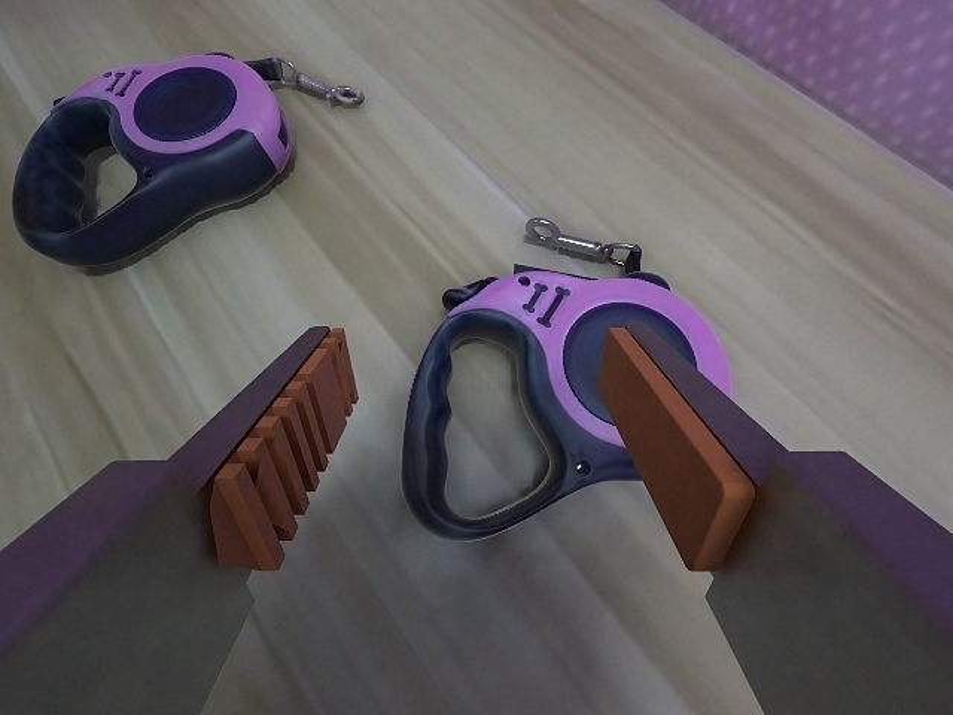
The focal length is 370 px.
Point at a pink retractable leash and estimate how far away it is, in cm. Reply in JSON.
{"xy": [581, 441], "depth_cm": 12.8}
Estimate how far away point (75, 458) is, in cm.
15.6
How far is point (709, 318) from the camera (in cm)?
17.3
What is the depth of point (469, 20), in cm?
24.0
